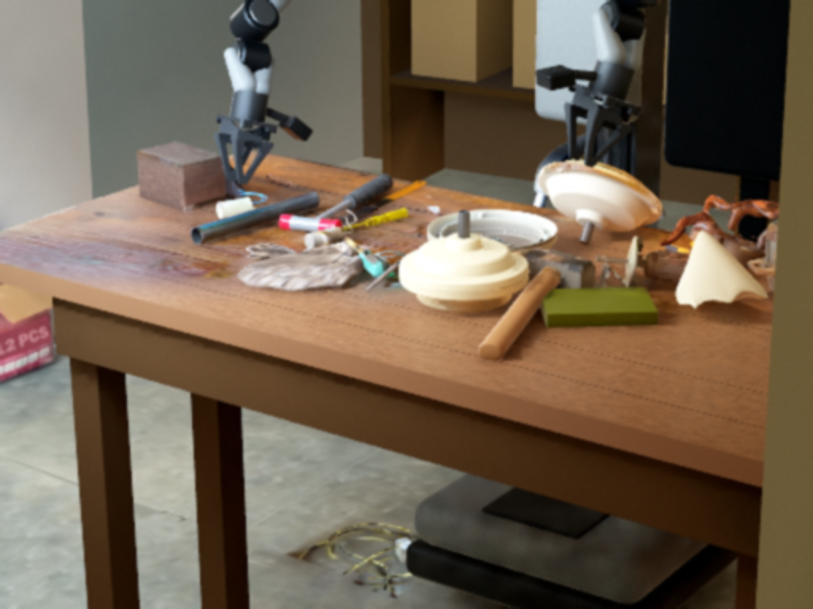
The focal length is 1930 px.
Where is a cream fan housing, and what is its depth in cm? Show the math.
Location: (466, 286)
Opposite edges: (425, 304), (499, 242)
Size in the image = sqrt((499 - 425)^2 + (304 - 242)^2) = 97 px
Actual size ≈ 14.0 cm
Depth = focal length * actual size / size in the image = 1930 * 14.0 / 97 = 278.6 cm
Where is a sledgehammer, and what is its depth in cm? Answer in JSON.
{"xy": [543, 270], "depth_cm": 271.6}
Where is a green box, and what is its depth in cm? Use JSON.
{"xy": [620, 302], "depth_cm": 263.1}
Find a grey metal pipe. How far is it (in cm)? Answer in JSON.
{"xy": [285, 205], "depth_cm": 306.8}
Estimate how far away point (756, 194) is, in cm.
420.4
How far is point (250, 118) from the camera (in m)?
3.05
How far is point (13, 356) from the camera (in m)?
4.62
